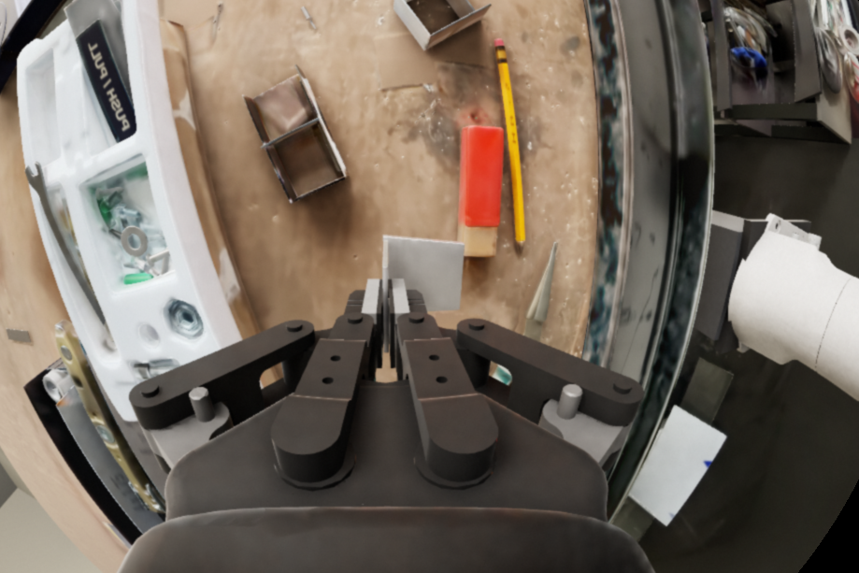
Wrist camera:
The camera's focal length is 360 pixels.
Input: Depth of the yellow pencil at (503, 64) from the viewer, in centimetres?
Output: 24.1 cm.
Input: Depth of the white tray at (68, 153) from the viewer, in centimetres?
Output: 17.4 cm.
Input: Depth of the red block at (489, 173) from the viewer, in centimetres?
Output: 24.3 cm.
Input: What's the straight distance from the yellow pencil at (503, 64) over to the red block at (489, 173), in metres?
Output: approx 0.087 m
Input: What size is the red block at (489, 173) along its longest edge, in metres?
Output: Approximately 0.093 m.
